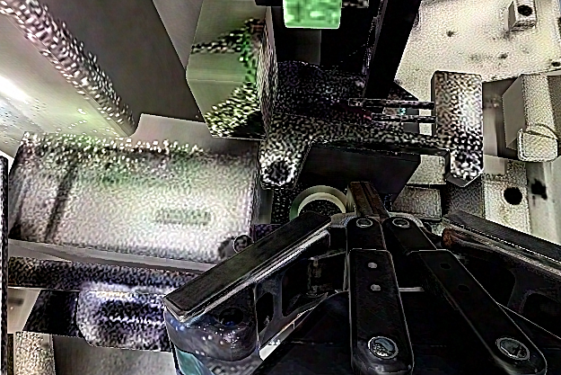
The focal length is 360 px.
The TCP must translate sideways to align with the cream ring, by 1.1 inches left.
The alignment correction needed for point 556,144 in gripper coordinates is 4.7 inches right and 0.5 inches up.
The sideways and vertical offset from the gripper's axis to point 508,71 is 4.1 inches right and 1.8 inches up.
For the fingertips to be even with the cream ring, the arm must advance 0.5 inches.
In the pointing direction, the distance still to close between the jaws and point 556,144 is 2.0 inches.
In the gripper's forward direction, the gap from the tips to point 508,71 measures 3.7 inches.
